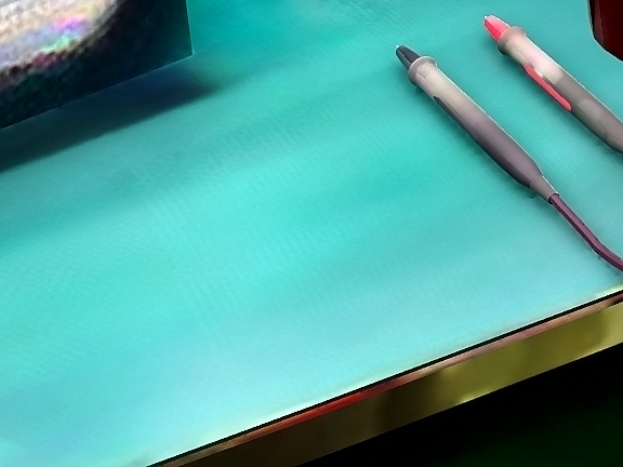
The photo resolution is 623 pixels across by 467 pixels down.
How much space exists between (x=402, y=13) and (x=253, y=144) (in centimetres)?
12.0

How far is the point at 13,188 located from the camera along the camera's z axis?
3.293 feet

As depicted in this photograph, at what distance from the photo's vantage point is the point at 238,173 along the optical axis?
1.000 meters

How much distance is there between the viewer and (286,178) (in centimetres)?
99.4

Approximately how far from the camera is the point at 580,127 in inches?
39.71

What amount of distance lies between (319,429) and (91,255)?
0.140 metres

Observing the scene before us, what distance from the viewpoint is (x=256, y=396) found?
88.2 centimetres

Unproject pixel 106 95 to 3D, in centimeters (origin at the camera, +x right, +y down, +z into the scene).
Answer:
(-9.1, -6.1, 105.7)

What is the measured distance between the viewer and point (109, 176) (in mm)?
1005

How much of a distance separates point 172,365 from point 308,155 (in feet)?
0.476

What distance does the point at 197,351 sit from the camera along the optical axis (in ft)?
2.972

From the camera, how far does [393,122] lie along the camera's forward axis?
1.022 m

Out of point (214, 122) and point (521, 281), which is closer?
point (521, 281)

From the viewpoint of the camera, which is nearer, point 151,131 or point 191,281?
point 191,281

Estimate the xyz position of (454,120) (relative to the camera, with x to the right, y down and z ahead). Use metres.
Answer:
(0.061, -0.048, 1.008)

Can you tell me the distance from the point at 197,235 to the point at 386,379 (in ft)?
0.402

